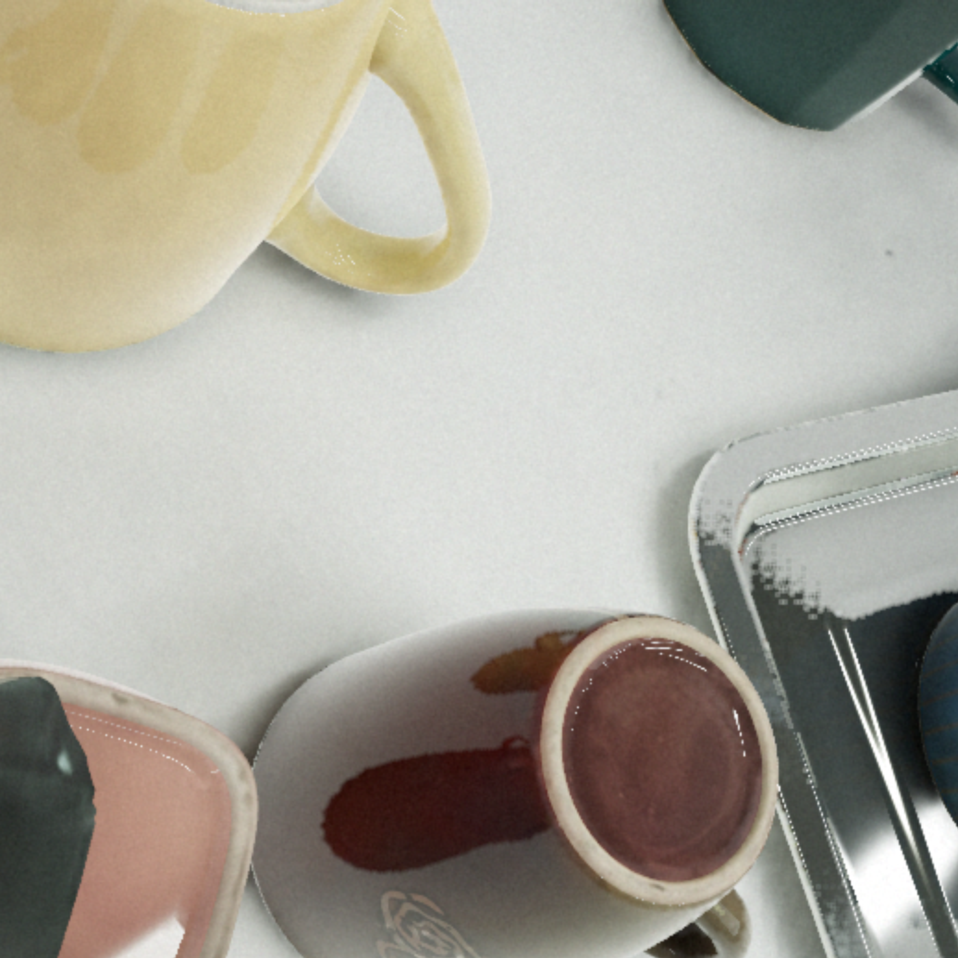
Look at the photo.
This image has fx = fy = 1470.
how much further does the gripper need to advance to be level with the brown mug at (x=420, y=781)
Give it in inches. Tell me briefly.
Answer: Looks like 2.6 inches.
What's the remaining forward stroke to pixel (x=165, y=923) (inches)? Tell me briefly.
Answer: About 1.0 inches along the axis.
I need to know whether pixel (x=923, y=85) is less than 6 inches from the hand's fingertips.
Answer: No.
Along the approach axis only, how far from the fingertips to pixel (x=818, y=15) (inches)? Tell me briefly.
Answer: 10.7 inches ahead.
